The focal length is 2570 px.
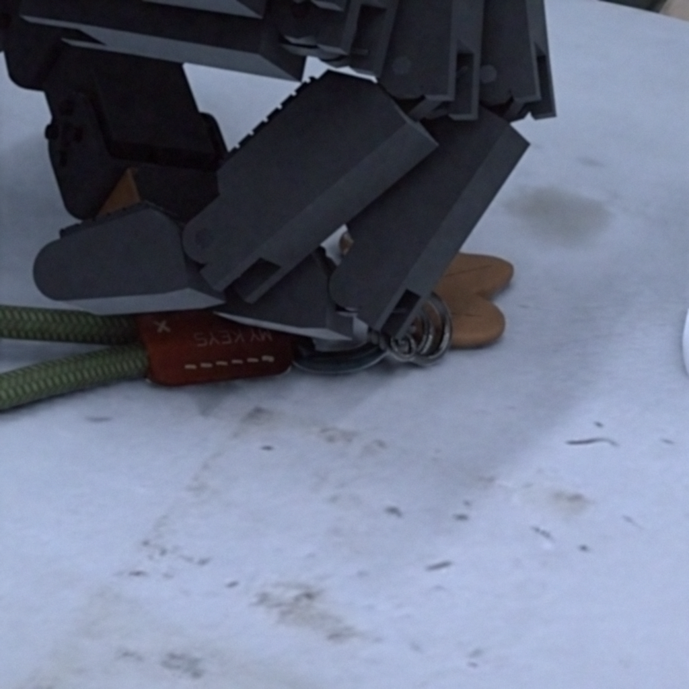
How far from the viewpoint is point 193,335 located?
0.555 m

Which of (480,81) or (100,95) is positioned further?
(100,95)

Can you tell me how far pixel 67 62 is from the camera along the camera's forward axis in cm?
60.0

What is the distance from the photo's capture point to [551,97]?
0.545 m

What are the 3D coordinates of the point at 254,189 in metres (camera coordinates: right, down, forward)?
(-0.018, -0.031, 0.507)

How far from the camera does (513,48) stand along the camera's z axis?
1.729 ft

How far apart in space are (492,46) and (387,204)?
0.039 m

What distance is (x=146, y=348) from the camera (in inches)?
21.66

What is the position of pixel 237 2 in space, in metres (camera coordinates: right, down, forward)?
(-0.019, -0.062, 0.464)

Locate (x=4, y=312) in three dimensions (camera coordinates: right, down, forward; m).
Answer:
(-0.072, -0.007, 0.544)

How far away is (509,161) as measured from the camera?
0.543 meters

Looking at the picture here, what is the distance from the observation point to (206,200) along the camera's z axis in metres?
0.578

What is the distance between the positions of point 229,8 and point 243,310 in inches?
3.35

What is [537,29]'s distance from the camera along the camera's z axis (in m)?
0.538

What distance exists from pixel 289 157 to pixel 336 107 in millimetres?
13

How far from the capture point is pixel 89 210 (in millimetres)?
585

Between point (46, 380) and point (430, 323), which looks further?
point (430, 323)

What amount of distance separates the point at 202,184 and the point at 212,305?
0.167 feet

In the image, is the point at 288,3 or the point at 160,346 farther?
the point at 160,346

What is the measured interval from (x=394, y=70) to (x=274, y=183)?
1.27 inches

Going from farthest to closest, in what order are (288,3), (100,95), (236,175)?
(100,95), (236,175), (288,3)

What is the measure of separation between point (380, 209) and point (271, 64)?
54mm

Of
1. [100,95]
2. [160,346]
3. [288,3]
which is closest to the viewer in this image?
[288,3]
